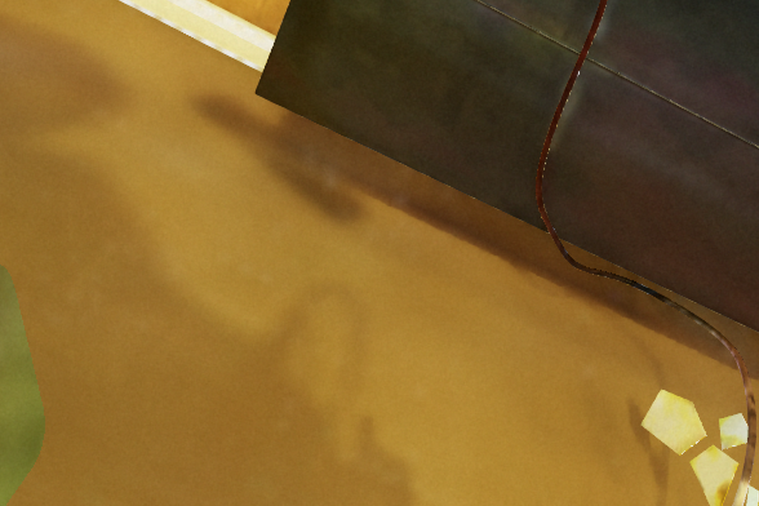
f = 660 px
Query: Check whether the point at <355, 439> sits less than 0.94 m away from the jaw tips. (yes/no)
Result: yes
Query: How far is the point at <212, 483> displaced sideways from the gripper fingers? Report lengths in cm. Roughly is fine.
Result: Roughly 11 cm to the left for the point at <212, 483>.
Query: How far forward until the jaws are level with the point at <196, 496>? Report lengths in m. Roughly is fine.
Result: I'd say 0.24 m.
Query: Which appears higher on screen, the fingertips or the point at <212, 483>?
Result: In the picture, the fingertips appear higher than the point at <212, 483>.
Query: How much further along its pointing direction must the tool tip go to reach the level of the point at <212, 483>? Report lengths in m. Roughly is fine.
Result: 0.25 m or so.
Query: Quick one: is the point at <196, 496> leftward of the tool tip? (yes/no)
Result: yes
